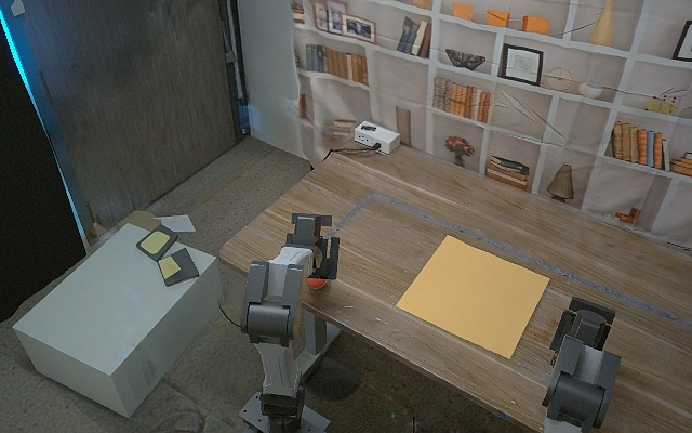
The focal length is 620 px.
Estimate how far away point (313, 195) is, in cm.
188.0
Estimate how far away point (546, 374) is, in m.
1.42
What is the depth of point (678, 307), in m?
1.57
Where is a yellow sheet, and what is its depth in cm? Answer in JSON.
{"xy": [470, 304], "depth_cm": 156.6}
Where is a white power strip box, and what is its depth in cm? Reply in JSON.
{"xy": [364, 130], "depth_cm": 205.7}
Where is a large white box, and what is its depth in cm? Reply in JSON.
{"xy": [143, 318], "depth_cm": 226.5}
